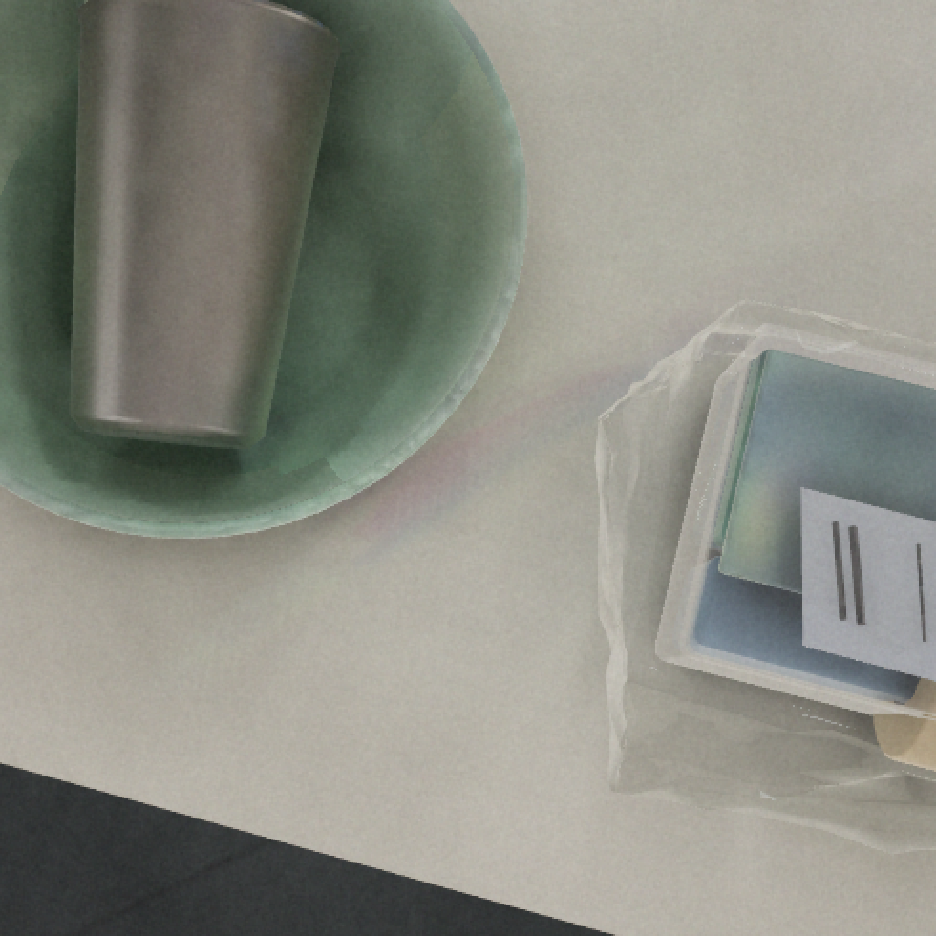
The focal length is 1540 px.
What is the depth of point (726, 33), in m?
0.381
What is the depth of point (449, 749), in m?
0.354
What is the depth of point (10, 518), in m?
0.364
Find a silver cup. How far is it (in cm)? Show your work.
Location: (184, 274)
Edge pixels: (74, 202), (303, 228)
Size in pixels = sqrt((303 - 74)^2 + (228 - 202)^2) = 230 px
True size: about 4.8 cm
Distance from the camera = focal length * true size / size in pixels = 1540 * 4.8 / 230 = 32.1 cm
